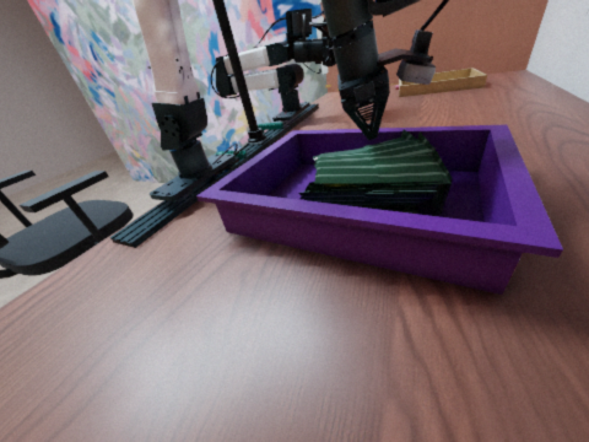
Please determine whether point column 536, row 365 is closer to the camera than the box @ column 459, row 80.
yes
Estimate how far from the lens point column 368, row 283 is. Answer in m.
about 0.261 metres
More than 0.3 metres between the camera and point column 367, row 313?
no
